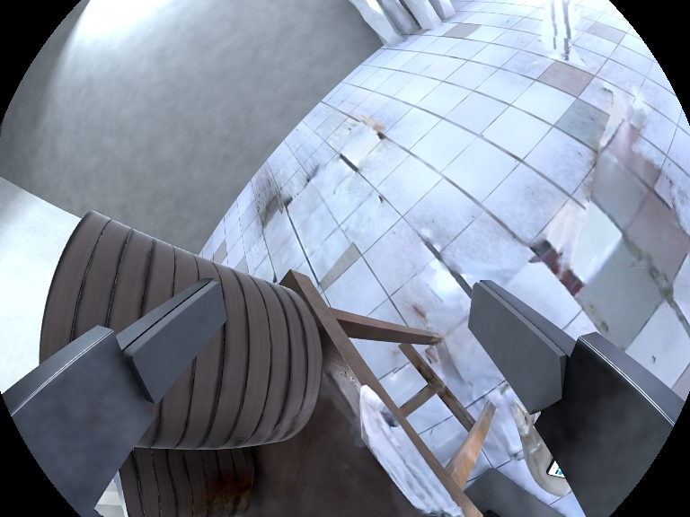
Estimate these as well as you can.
**Estimate the real-world distance between pixel 217,319 and pixel 452,400.**
They're about 80.1 cm apart.

**From where this photo was taken, how far away is pixel 294,319?**
Maybe 27.0 cm.

**Compute the depth difference, pixel 374,162 minus pixel 452,400.**
Pixel 374,162 sits 94.0 cm further back.

**How far back from pixel 324,442 is pixel 414,406 along the optical axis?**
Looks like 42.6 cm.

**From this vantage point, how far off is pixel 414,413?**
I'd estimate 91.9 cm.

**Depth estimate for pixel 217,319, please.**
About 7.2 cm.

**Pixel 374,162 from pixel 324,442, distance?**
roughly 159.1 cm

